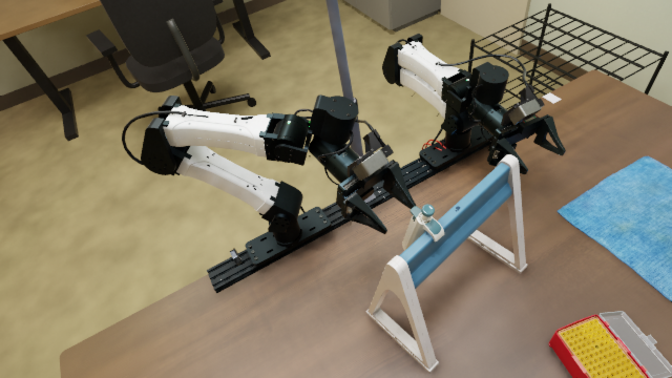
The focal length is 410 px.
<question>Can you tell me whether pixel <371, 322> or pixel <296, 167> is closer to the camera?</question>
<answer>pixel <371, 322></answer>
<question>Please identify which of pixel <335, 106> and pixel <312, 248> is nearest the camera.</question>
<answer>pixel <335, 106></answer>
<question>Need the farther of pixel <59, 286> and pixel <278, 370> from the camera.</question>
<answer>pixel <59, 286></answer>
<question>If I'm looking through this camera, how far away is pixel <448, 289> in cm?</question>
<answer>86.0</answer>
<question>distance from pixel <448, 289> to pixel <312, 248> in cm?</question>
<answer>32.0</answer>
